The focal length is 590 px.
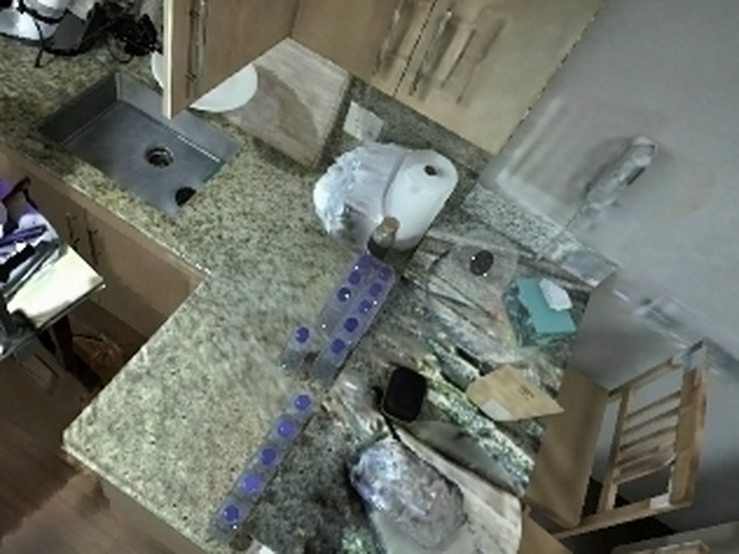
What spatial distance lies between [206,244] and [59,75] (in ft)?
2.623

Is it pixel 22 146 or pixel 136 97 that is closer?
pixel 22 146

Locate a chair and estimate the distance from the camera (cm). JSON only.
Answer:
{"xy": [548, 485], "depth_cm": 186.5}

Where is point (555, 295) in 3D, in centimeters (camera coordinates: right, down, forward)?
(48.0, 4.9, 159.9)

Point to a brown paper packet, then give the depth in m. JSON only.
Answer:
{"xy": [499, 396], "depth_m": 1.448}

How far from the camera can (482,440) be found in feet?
4.864

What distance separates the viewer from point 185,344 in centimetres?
149.1

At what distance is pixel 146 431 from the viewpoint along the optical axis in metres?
1.350

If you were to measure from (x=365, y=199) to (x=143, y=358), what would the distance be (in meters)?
0.766

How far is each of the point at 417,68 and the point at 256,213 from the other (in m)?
0.732

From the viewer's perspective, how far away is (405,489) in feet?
4.276

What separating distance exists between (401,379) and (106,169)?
1214 millimetres

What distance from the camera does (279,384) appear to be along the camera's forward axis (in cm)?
151.6

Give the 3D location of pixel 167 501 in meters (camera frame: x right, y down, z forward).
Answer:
(-0.457, 0.507, 1.288)

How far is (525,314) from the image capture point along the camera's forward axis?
5.331ft

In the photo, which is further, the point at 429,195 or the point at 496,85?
the point at 429,195

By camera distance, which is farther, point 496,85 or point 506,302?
point 506,302

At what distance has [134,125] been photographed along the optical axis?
2016mm

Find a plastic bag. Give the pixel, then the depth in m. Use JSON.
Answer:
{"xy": [426, 517], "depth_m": 1.294}

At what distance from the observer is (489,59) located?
1.172 meters
